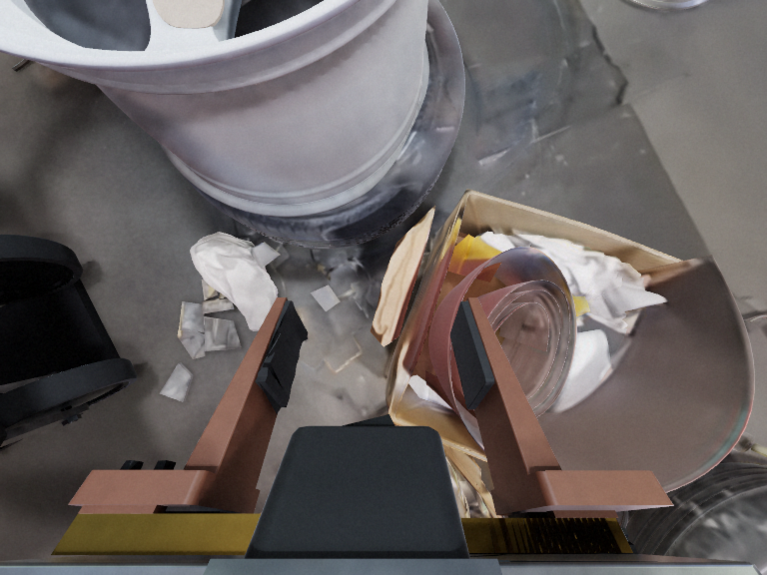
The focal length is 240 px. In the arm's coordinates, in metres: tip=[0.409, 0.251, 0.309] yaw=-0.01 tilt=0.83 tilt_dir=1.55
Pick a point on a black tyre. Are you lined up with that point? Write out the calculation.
Black tyre: pixel (347, 227)
Going straight down, the gripper lands at: (379, 306)
Offset right in the image ≈ -0.058 m
Offset up in the image ≈ 0.137 m
Image right, in the arm's axes = (cos(yaw), sin(yaw)) = (cos(-0.01), sin(-0.01)) = (1.000, -0.010)
Image up, in the arm's axes = (-sin(yaw), cos(yaw)) = (0.010, 1.000)
Move = offset right × image right + offset up × image up = -0.058 × (1.000, -0.010) + 0.137 × (0.010, 1.000) = (-0.057, 0.138) m
Goal = tip + move = (0.409, 0.251) + (-0.057, 0.138) = (0.352, 0.389) m
Distance to move = √((-0.057)² + 0.138²) = 0.149 m
Lined up (within 0.02 m)? 0.149 ≥ 0.02, so no
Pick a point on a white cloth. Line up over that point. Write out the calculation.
White cloth: pixel (217, 251)
Going straight down, the gripper lands at: (379, 306)
Offset right in the image ≈ -0.286 m
Offset up in the image ≈ 0.095 m
Image right, in the arm's axes = (cos(yaw), sin(yaw)) = (cos(-0.01), sin(-0.01)) = (1.000, -0.010)
Image up, in the arm's axes = (-sin(yaw), cos(yaw)) = (0.010, 1.000)
Move = offset right × image right + offset up × image up = -0.286 × (1.000, -0.010) + 0.095 × (0.010, 1.000) = (-0.285, 0.098) m
Goal = tip + move = (0.409, 0.251) + (-0.285, 0.098) = (0.124, 0.349) m
Distance to move = √((-0.285)² + 0.098²) = 0.301 m
Lined up to begin with (within 0.02 m)? 0.301 ≥ 0.02, so no
